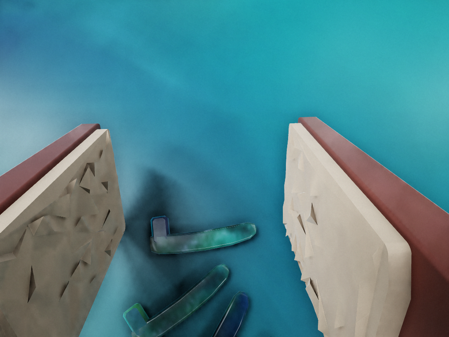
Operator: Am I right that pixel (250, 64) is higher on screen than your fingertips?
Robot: Yes.
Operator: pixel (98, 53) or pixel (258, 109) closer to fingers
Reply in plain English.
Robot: The closer one is pixel (258, 109).
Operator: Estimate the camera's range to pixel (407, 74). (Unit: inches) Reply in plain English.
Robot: Roughly 3.5 inches from the viewpoint.
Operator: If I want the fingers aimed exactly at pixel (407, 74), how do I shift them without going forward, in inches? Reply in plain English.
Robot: The offset is 2.1 inches right and 0.6 inches up.
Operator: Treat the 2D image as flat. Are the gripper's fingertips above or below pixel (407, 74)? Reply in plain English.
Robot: In the 2D image, the gripper's fingertips are below pixel (407, 74).
